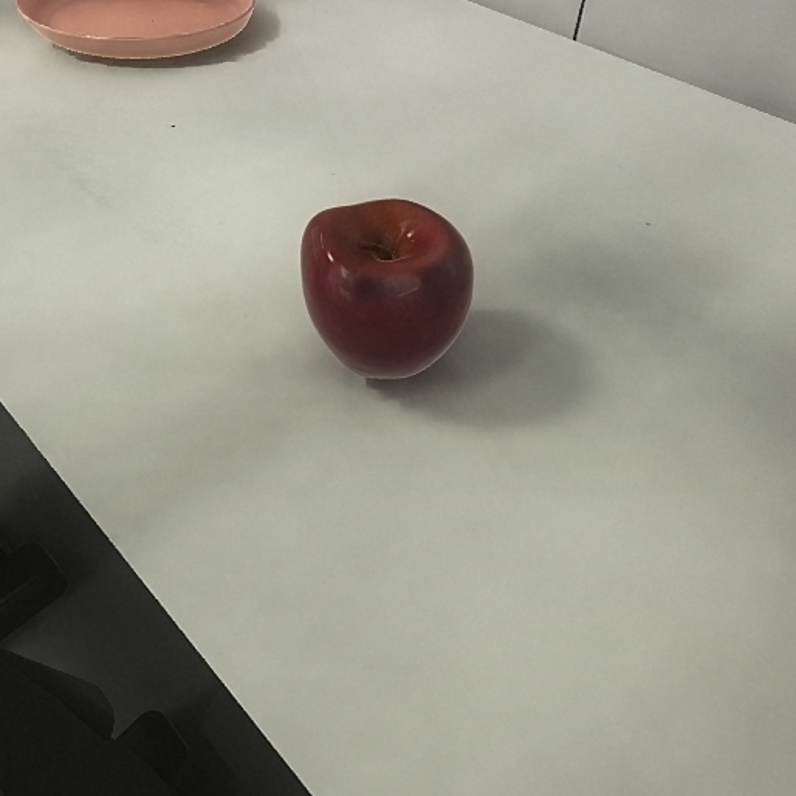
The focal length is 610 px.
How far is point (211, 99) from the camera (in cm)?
48.3
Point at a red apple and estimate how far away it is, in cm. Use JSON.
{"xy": [367, 296], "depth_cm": 23.1}
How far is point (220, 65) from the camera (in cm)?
52.7
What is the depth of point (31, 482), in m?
1.03
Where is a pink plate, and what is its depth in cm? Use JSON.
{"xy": [135, 6], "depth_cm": 59.1}
